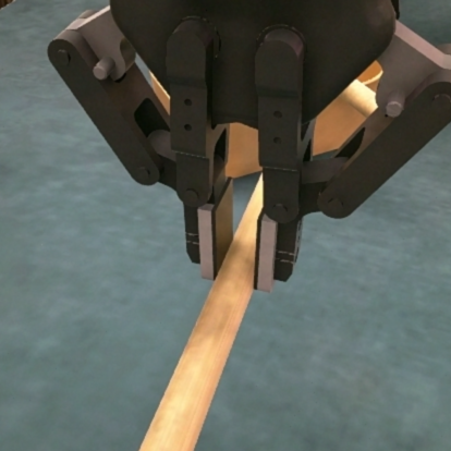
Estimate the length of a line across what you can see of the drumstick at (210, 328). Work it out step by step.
Actual size ≈ 1.4 cm
Opposite edges: (197, 322), (234, 338)
Size in pixels = √((234 - 197)² + (338 - 322)²) = 40 px
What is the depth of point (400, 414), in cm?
32.6
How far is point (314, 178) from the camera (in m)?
0.221
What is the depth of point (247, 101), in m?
0.204
